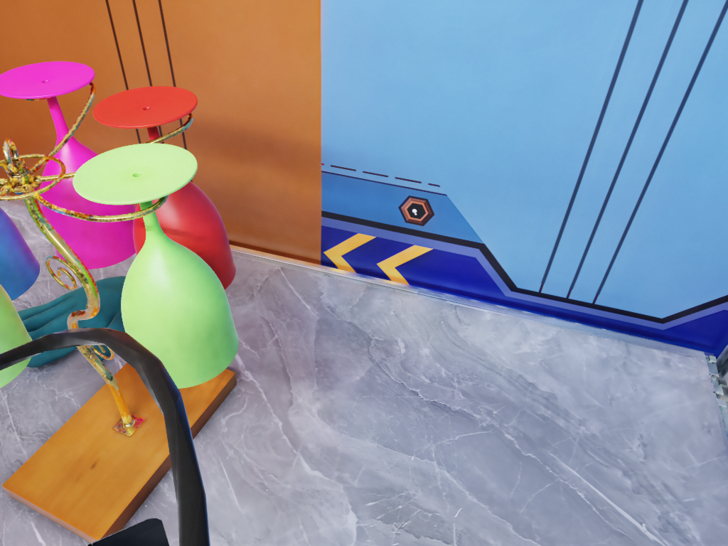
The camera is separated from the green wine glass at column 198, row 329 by 0.404 meters.
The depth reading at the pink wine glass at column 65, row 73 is 0.461 meters.
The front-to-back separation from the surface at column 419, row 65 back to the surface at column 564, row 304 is 0.153 meters.
